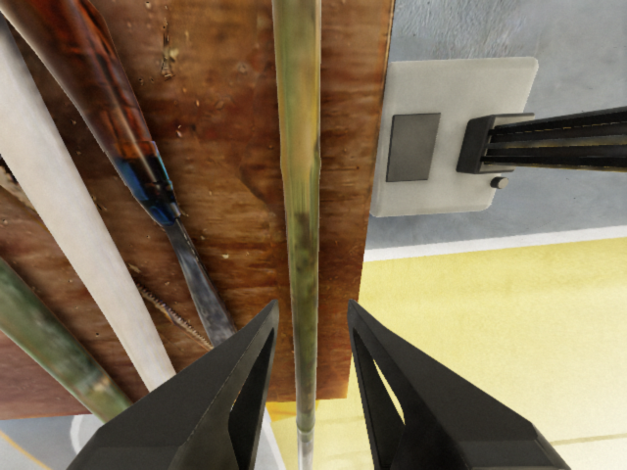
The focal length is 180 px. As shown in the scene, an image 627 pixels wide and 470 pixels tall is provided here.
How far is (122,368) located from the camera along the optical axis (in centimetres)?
23.0

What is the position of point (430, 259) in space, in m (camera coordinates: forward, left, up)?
(1.017, -0.645, -0.138)

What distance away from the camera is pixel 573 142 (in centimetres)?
35.4

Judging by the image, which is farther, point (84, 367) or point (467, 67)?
point (467, 67)

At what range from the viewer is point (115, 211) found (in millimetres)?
153

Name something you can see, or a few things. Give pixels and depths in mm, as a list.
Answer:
- long green bamboo pole [42,346]: 176 mm
- long pale pole [38,138]: 108 mm
- machete [104,95]: 103 mm

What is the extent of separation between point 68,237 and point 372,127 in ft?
0.74

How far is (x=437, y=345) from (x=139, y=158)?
1.76 metres

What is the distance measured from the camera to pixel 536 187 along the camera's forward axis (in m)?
0.88

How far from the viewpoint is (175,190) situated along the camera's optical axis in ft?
0.49

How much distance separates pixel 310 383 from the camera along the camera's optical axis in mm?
219

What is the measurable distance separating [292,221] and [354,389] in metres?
1.87

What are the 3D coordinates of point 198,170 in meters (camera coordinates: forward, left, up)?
(0.144, 0.090, 0.050)

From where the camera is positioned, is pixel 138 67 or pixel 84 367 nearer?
pixel 138 67

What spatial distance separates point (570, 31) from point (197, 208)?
1.32 meters

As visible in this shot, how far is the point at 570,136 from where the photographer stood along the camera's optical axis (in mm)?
367

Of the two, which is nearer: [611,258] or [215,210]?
[215,210]

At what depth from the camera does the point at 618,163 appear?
304mm
